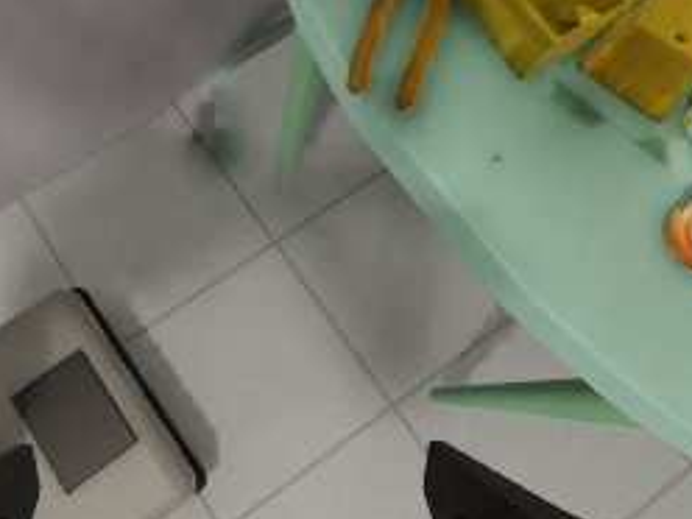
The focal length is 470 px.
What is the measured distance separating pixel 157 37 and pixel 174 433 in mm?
804

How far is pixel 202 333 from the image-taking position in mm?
1023

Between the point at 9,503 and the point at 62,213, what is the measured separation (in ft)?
3.71

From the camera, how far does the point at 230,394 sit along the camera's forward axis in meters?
1.01

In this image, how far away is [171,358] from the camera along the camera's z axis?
0.99m

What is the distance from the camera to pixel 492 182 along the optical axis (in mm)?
370

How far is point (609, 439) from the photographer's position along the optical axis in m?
1.18

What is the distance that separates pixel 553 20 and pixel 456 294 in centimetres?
81.5

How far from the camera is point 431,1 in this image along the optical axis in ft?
1.24

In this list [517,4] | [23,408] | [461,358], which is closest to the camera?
[517,4]

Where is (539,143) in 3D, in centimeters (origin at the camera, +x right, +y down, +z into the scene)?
(12.9, -8.4, 38.6)

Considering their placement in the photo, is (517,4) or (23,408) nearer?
(517,4)

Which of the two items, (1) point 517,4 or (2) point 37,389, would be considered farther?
(2) point 37,389

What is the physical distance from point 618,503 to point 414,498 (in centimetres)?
42.2

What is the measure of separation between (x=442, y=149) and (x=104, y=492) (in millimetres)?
772

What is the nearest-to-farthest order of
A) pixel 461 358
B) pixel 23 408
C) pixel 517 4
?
pixel 517 4
pixel 23 408
pixel 461 358

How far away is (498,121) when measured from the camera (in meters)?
0.38

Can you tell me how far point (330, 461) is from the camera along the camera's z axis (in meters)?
1.02

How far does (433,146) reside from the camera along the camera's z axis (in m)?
0.37

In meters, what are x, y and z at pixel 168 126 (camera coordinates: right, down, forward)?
(-0.461, -0.336, 1.122)

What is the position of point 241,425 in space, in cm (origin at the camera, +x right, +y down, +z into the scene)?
(-24.2, 36.3, 99.8)

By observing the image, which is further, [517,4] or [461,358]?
[461,358]
